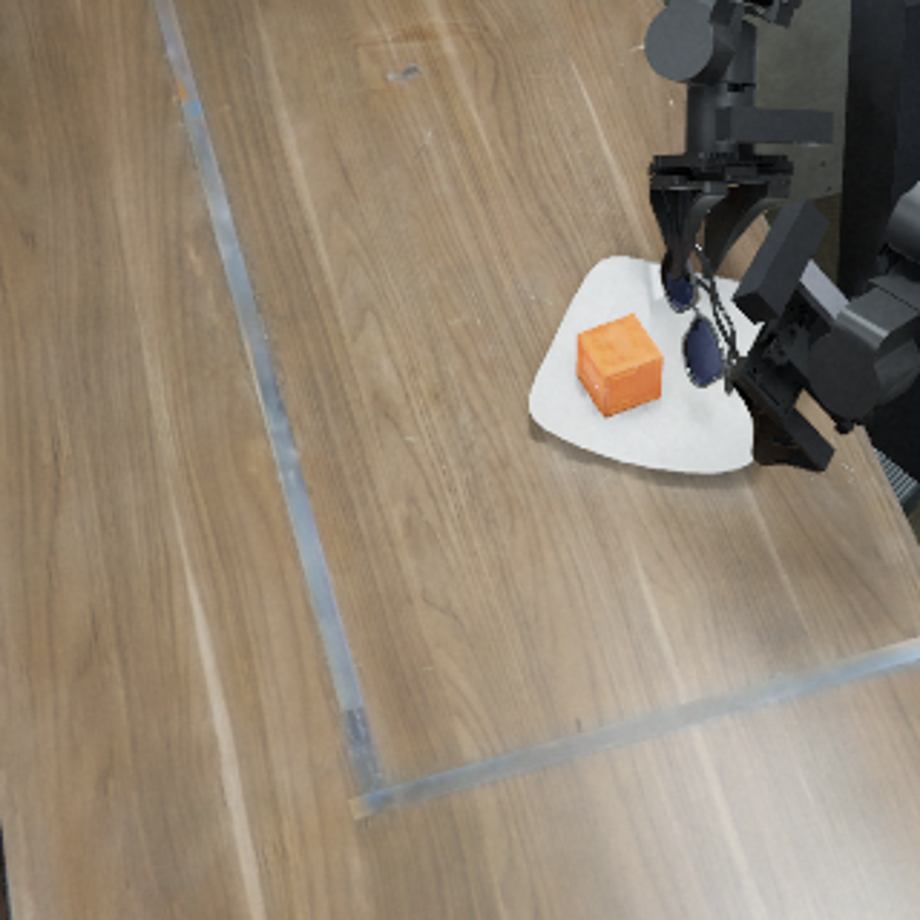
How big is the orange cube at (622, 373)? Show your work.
True size ≈ 7.5 cm
Edge pixels: (603, 325), (636, 407)
Size in the image = √((636 − 603)² + (407 − 325)²) = 88 px
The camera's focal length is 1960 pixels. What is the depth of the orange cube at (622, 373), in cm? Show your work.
Depth = focal length × true size / size in the image = 1960 × 7.5 / 88 = 167.0 cm
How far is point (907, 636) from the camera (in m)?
1.506
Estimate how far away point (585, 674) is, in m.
1.504
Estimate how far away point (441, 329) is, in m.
1.722
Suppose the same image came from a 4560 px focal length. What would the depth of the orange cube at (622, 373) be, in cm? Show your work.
Depth = focal length × true size / size in the image = 4560 × 7.5 / 88 = 388.6 cm
